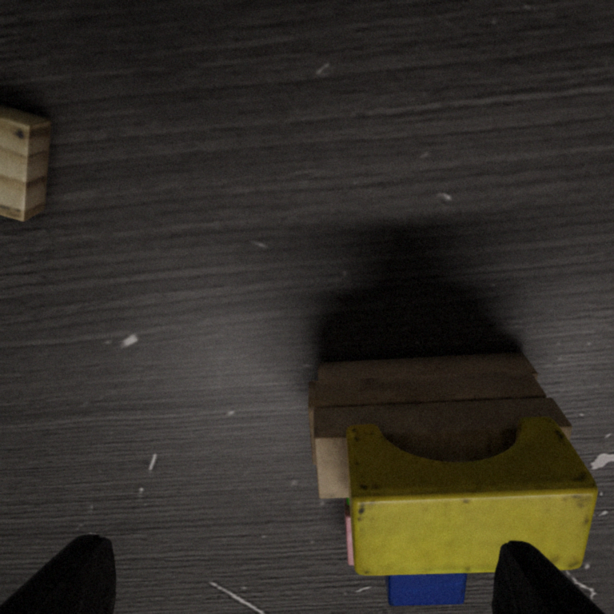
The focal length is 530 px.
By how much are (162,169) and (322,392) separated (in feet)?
0.29

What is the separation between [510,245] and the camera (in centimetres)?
17.5

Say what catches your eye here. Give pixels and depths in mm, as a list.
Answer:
- natural wood block (512, 380): 173 mm
- yellow block (557, 497): 125 mm

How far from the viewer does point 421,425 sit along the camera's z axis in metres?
0.16

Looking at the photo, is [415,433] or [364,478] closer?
[364,478]

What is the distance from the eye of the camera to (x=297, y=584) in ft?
0.82

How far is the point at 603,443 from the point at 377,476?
12.8 cm

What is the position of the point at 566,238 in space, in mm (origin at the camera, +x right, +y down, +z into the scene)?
(85, -23, 173)

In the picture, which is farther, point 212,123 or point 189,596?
point 189,596

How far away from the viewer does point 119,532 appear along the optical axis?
23.6cm

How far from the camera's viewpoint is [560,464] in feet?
0.43

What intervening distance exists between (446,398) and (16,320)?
152mm

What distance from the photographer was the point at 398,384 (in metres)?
0.17

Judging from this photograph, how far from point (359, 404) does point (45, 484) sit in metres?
0.15

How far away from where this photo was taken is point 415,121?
158mm

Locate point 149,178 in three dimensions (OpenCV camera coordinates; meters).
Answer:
(-0.050, -0.041, 0.166)

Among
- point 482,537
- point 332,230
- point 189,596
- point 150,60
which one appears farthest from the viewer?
point 189,596

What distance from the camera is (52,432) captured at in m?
0.21
